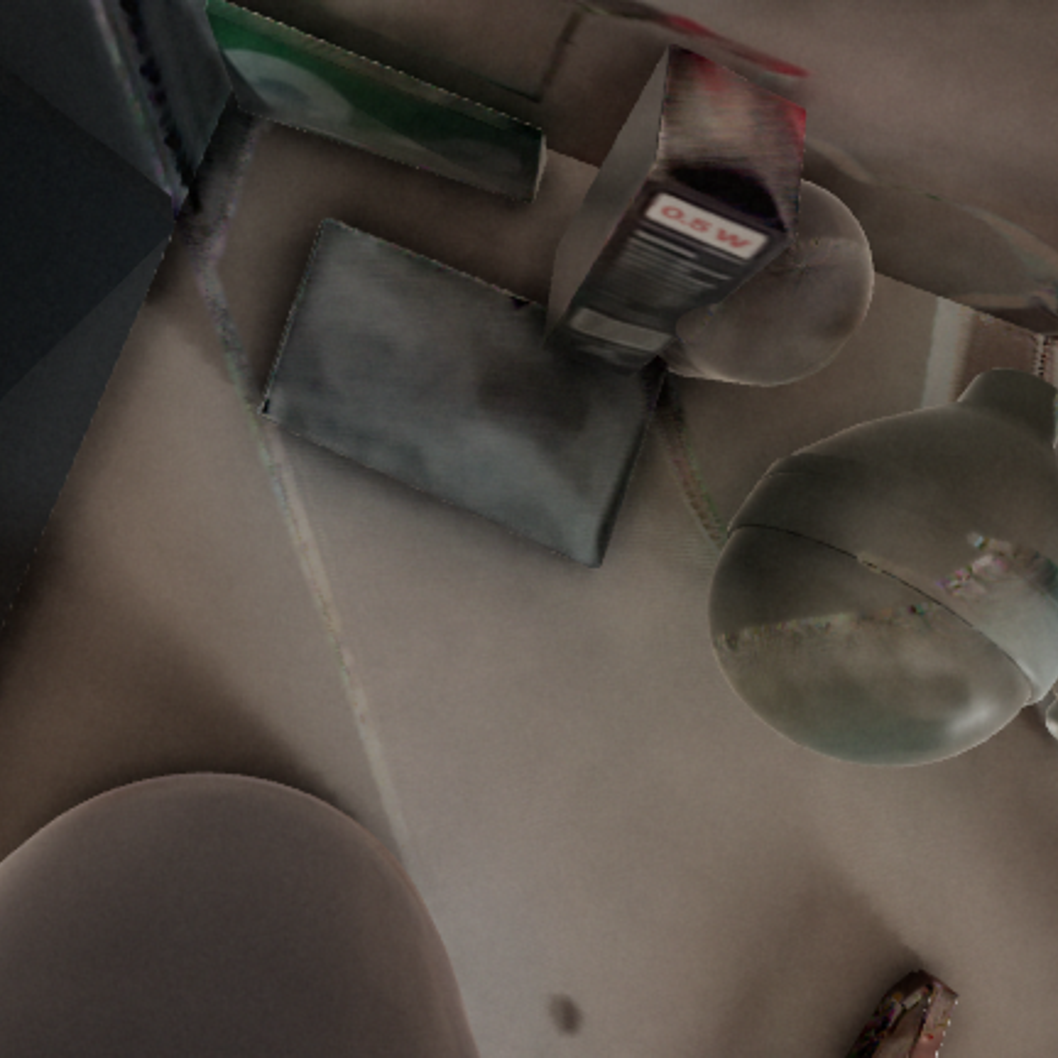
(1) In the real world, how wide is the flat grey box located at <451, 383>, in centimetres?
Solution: 6.0cm
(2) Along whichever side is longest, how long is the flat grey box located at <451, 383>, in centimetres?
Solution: 10.4cm
